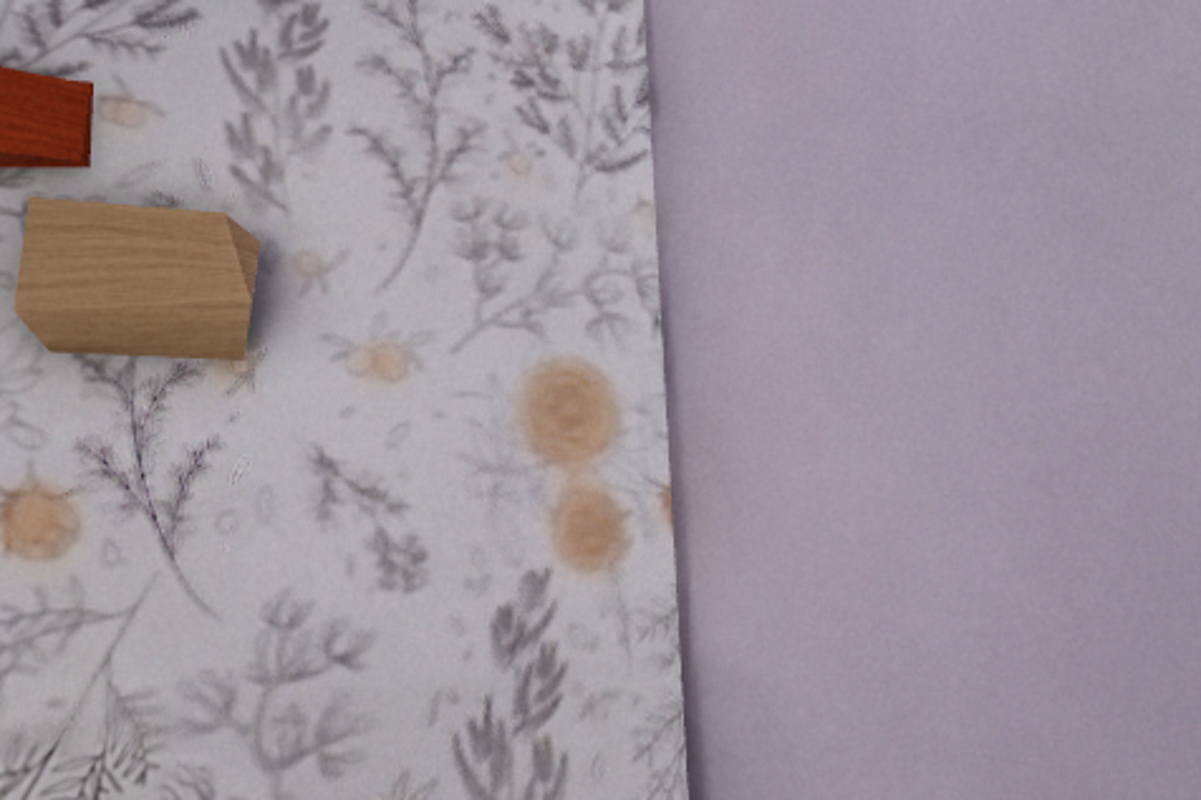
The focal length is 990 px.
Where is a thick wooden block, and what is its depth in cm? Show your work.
Pixel: (180, 296)
Endpoints: (130, 355), (142, 207)
Apparent size = √((142 - 130)² + (355 - 207)²) = 148 px
Real size ≈ 4.4 cm
Depth = focal length · real size / apparent size = 990 · 4.4 / 148 = 29.4 cm
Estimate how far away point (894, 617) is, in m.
0.255
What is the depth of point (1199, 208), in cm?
19.1
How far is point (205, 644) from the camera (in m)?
0.277
